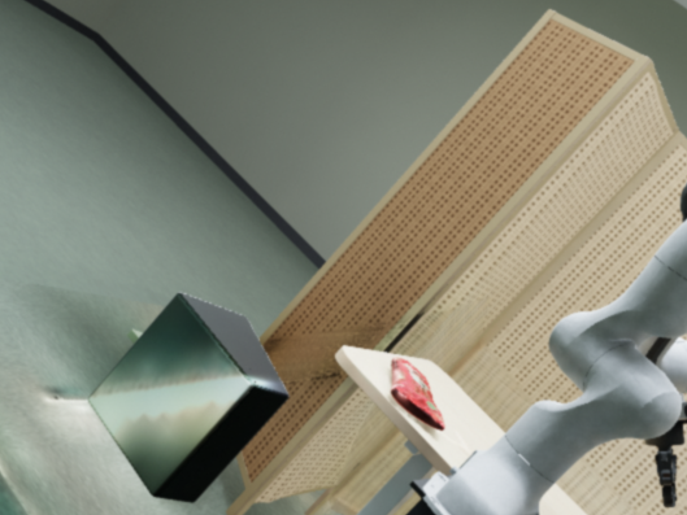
Distance, the spot at pixel (422, 409) to the red snack bag located at (413, 382)?
Options: 2 centimeters | 6 centimeters | 4 centimeters | 10 centimeters
Answer: 10 centimeters
Please give distance of the spot at pixel (411, 462) from the spot at pixel (631, 347).
Options: 72 centimeters | 129 centimeters
Answer: 72 centimeters
I need to know which is nearer the camera, the spot at pixel (494, 305) or the spot at pixel (422, 409).
Options: the spot at pixel (422, 409) | the spot at pixel (494, 305)
Answer: the spot at pixel (422, 409)
Could you work out the distance between the spot at pixel (601, 400) and the spot at pixel (459, 433)?
Options: 59 centimeters | 118 centimeters
Answer: 59 centimeters
dist the spot at pixel (508, 367) to the spot at pixel (494, 305)?
Options: 21 centimeters | 15 centimeters | 29 centimeters | 10 centimeters
Answer: 29 centimeters
